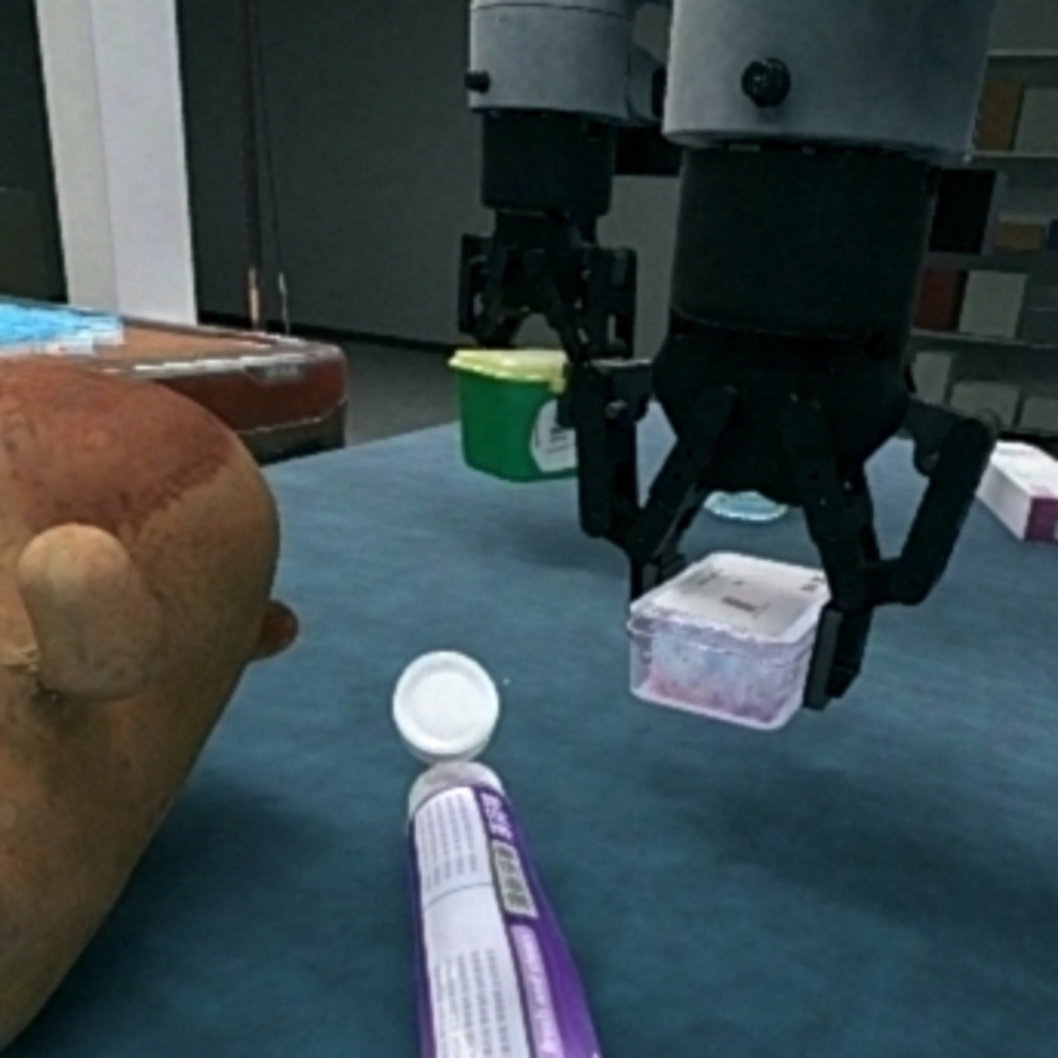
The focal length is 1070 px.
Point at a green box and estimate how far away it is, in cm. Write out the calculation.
Pixel: (509, 432)
Edge pixels: (513, 378), (521, 482)
Span in pixels = sqrt((521 - 513)^2 + (482 - 378)^2) = 104 px
Real span ≈ 6.0 cm
Distance from the camera = focal length * real span / span in pixels = 1070 * 6.0 / 104 = 61.7 cm
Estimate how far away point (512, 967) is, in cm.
25.8
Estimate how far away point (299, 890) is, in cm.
32.7
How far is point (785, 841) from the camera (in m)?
0.371
